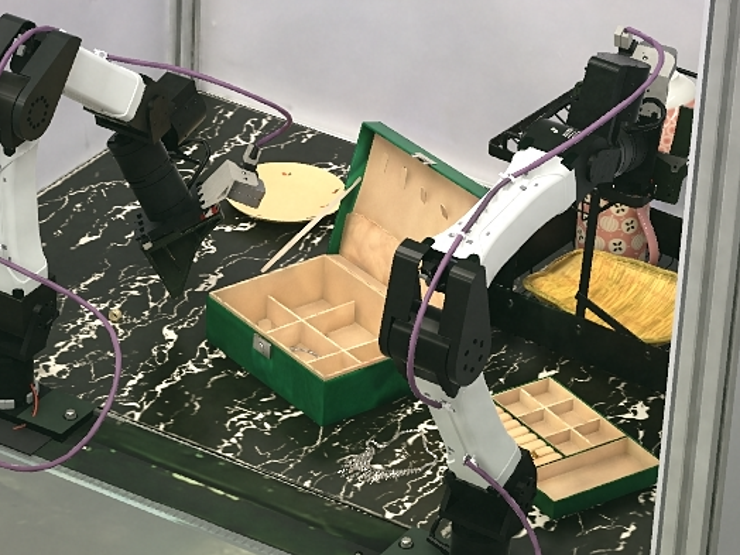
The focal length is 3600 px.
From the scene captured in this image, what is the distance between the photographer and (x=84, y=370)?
408.5cm

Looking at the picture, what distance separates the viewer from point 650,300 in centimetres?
421.6

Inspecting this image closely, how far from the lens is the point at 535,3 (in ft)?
14.425

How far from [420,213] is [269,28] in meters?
0.605

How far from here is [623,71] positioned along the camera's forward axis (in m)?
3.612

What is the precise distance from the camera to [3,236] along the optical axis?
12.765 ft

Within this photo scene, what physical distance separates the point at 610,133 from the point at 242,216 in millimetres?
895

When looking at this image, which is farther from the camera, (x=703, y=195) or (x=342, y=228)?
(x=342, y=228)

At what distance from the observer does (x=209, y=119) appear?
463.3 centimetres

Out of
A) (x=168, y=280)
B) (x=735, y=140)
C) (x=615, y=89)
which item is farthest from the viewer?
(x=168, y=280)

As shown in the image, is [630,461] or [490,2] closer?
[630,461]

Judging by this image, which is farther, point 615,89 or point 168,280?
point 168,280

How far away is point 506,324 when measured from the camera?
415.0cm

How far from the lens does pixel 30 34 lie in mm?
3808

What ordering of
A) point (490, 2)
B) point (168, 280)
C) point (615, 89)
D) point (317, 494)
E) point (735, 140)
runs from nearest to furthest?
point (735, 140)
point (615, 89)
point (317, 494)
point (168, 280)
point (490, 2)

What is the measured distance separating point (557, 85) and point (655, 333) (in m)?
0.418

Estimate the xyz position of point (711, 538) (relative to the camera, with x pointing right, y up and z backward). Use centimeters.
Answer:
(30.8, -23.6, -324.2)

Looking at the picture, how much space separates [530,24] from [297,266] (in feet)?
1.533

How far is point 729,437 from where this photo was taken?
3.198 m

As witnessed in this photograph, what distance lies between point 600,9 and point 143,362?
0.725 metres

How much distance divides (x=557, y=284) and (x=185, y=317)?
1.432 ft

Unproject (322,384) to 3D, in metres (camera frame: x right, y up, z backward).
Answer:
(-0.052, -0.119, -3.976)

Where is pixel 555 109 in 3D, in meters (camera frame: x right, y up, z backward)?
(0.188, 0.170, -3.643)
